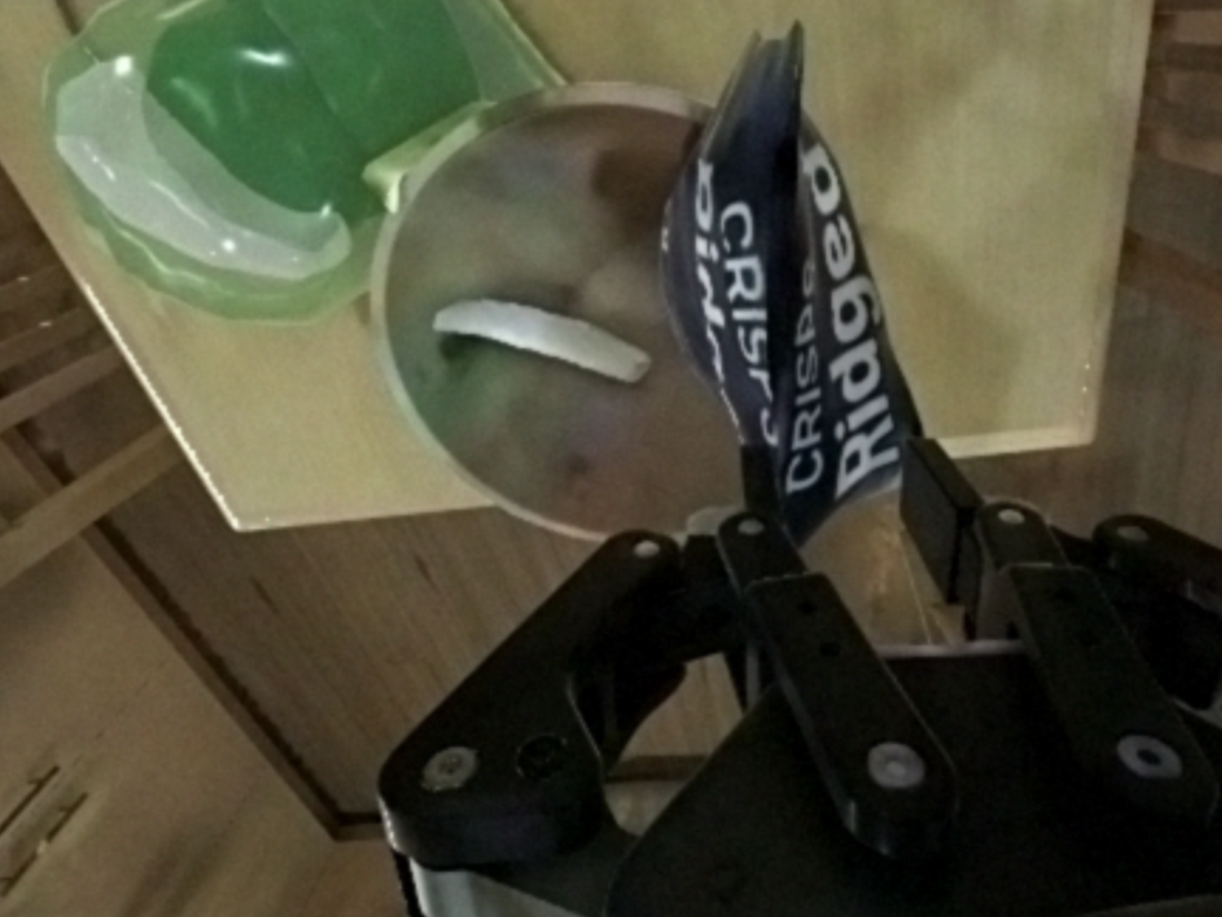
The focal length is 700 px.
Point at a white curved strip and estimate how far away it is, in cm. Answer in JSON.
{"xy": [513, 324], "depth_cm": 46.8}
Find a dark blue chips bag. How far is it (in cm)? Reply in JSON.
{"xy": [770, 332], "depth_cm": 21.6}
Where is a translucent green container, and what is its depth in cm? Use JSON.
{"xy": [270, 117], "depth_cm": 32.4}
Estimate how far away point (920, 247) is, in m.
0.485
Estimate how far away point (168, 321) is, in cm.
53.3
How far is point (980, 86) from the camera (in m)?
0.433
